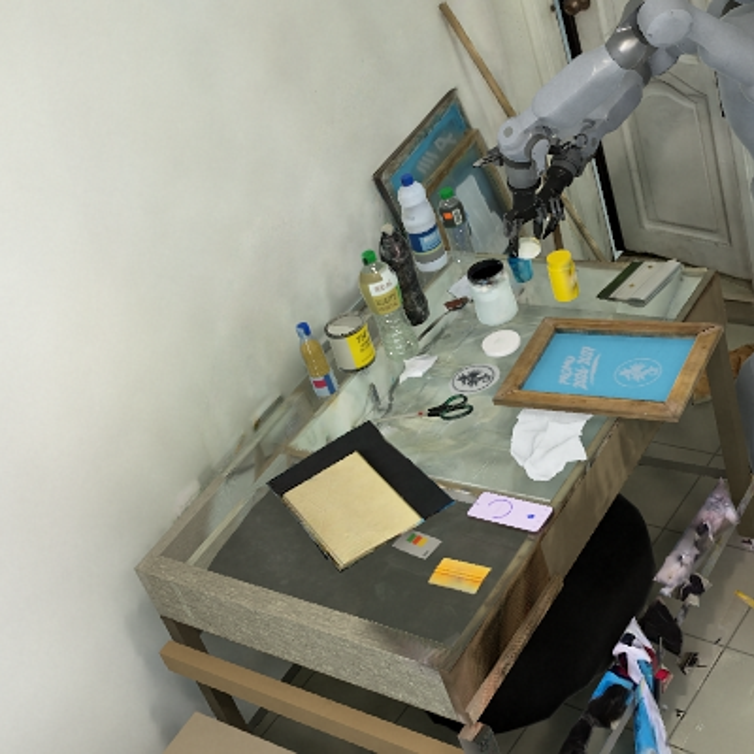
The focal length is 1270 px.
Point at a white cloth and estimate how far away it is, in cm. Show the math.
Pixel: (534, 443)
Edges: (512, 442), (584, 449)
Size in the image = sqrt((584 - 512)**2 + (449 - 442)**2) = 72 px
Real size ~ 14.7 cm
Distance = focal length * real size / size in the image = 1270 * 14.7 / 72 = 259.3 cm
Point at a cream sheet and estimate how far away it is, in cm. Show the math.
Pixel: (351, 487)
Edges: (319, 537), (385, 480)
Size in the image = sqrt((385 - 319)**2 + (537 - 480)**2) = 87 px
Real size ~ 18.8 cm
Distance = focal length * real size / size in the image = 1270 * 18.8 / 87 = 274.4 cm
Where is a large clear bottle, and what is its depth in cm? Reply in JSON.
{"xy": [387, 289], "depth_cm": 284.6}
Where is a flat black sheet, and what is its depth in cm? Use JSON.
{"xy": [404, 479], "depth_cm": 262.0}
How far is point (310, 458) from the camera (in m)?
2.791
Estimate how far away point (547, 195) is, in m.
3.060
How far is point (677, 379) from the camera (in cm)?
254.2
